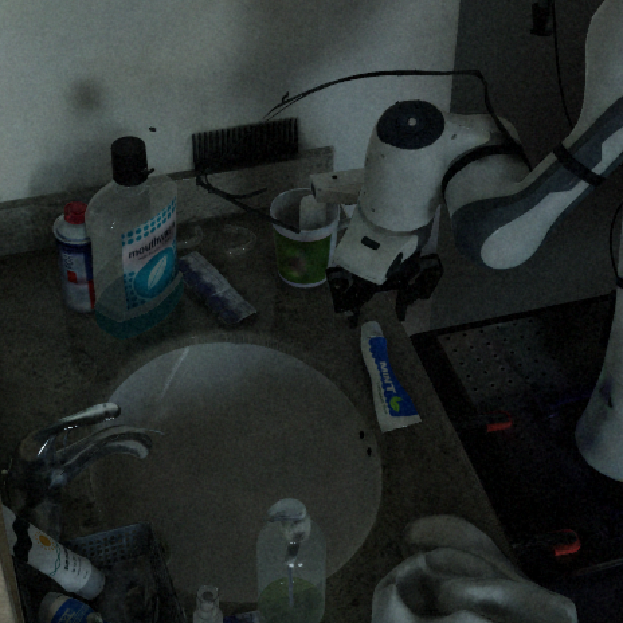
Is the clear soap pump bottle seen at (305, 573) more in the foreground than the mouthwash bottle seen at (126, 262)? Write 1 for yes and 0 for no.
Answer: 1
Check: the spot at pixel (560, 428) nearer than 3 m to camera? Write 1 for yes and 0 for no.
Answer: 1
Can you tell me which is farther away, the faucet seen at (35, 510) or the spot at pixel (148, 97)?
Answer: the spot at pixel (148, 97)
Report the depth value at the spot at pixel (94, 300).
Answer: 1.89 m
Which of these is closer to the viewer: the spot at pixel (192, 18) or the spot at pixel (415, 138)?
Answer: the spot at pixel (415, 138)
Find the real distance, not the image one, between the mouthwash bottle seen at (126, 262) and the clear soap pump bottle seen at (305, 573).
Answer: 0.50 m
